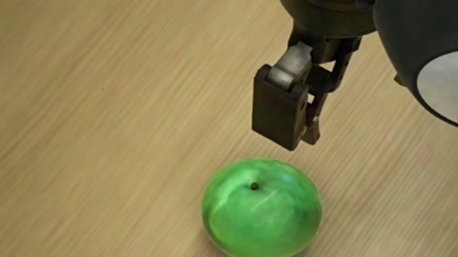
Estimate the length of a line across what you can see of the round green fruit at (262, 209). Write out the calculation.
Real size ~ 8.3 cm
Endpoints: (200, 209), (322, 209)
Apparent size = 322 - 200 = 122 px
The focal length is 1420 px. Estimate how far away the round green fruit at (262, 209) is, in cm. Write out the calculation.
Depth = focal length * real size / apparent size = 1420 * 8.3 / 122 = 96.6 cm
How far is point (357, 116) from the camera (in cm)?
106.4
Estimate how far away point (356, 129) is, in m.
1.06
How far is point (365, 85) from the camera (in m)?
1.07
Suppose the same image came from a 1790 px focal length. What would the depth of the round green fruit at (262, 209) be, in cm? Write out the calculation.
Depth = focal length * real size / apparent size = 1790 * 8.3 / 122 = 121.8 cm
